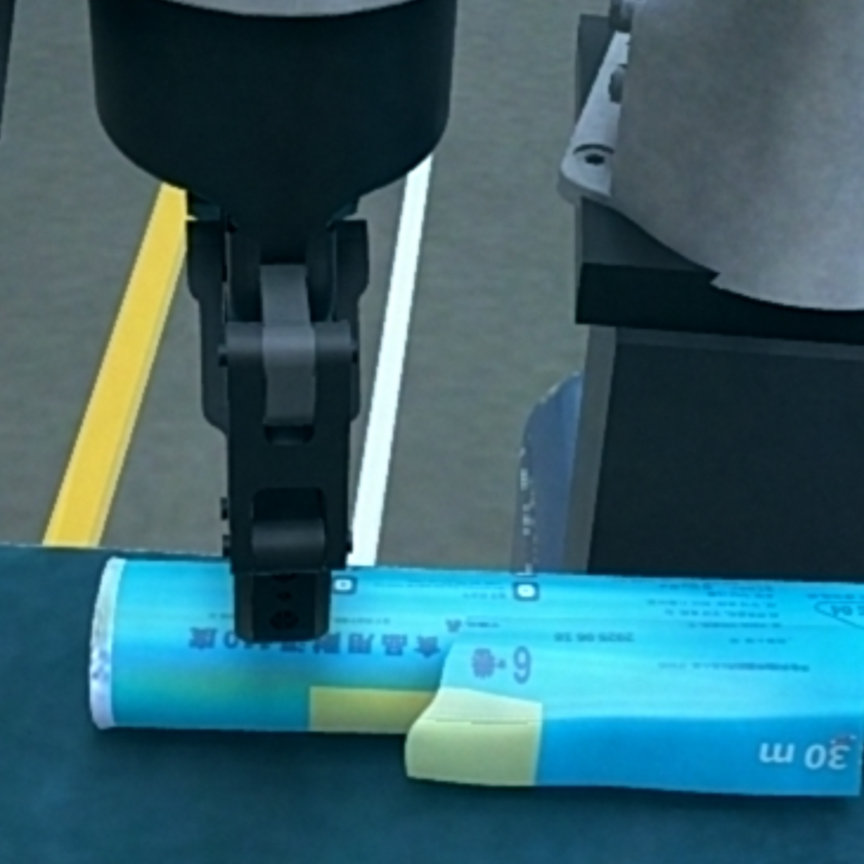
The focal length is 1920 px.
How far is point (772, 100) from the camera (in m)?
0.659
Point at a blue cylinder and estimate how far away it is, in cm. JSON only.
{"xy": [659, 697], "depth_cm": 50.1}
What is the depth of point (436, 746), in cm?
49.8
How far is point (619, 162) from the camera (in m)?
0.711
